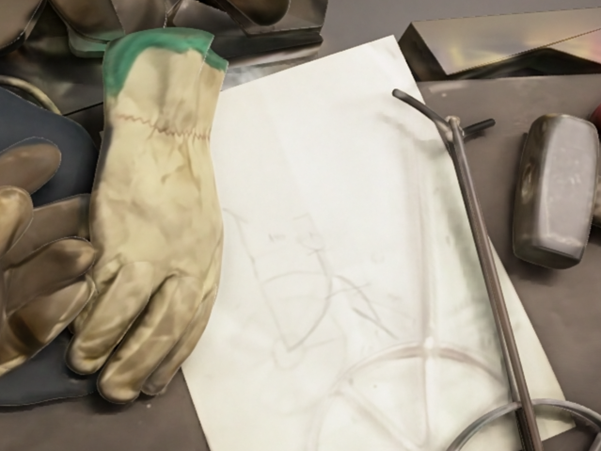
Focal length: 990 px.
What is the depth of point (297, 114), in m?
0.708
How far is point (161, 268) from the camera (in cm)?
60.4
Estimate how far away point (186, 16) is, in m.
0.739
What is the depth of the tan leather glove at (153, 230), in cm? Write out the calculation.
Actual span ≈ 23.6 cm
Endpoints: (131, 401), (180, 27)
Apparent span = √((180 - 131)² + (401 - 27)²) = 377 px
Distance = focal length × actual span / apparent span = 990 × 23.6 / 377 = 62.0 cm
